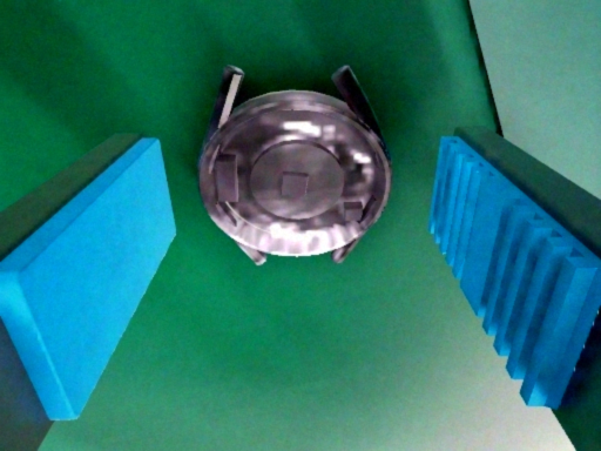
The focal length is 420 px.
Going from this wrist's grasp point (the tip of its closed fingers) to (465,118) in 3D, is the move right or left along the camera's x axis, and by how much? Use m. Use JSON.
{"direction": "right", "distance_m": 0.036}

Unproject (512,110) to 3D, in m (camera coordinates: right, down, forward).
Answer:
(0.044, -0.024, 0.085)

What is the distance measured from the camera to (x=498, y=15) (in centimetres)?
7.3

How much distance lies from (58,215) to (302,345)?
116 mm

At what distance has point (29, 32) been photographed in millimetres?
77

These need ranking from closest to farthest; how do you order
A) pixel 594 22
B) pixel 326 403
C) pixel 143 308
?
pixel 594 22 → pixel 143 308 → pixel 326 403

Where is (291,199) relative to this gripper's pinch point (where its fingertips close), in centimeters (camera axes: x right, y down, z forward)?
(-0.2, 0.2, 0.9)

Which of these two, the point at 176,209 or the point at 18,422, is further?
the point at 176,209

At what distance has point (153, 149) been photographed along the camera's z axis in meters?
0.08

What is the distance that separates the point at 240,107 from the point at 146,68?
0.02 m

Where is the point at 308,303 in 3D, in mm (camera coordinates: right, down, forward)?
(2, 25, 135)

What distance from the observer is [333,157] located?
0.09 meters

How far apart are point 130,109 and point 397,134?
0.06 metres

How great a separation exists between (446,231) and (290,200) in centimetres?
3.5

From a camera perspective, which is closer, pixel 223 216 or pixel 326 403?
pixel 223 216

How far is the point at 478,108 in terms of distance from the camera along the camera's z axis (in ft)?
0.29

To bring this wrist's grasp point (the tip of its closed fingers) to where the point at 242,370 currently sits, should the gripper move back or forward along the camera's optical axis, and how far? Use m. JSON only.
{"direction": "forward", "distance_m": 0.080}

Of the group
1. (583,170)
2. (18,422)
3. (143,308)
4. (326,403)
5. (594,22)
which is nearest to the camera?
(18,422)

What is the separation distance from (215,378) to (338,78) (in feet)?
0.45

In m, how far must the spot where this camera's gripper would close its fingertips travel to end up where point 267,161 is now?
0.009

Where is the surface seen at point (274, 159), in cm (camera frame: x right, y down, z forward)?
(-0.6, -1.4, 8.7)

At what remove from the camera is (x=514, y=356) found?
2.07 inches

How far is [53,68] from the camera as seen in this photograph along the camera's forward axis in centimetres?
8.2

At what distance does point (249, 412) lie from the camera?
19.3 cm

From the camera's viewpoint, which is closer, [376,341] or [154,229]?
[154,229]

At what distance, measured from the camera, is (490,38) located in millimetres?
75

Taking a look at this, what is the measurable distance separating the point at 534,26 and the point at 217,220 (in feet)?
0.24
